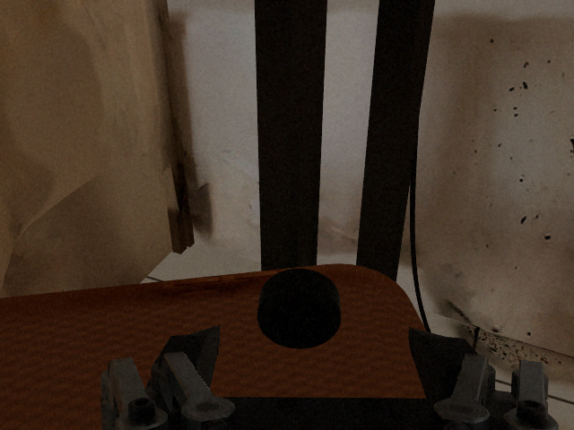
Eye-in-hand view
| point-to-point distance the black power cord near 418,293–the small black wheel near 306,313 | 56.9 cm. |
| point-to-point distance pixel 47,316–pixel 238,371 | 11.2 cm. |
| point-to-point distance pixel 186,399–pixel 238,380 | 15.5 cm. |
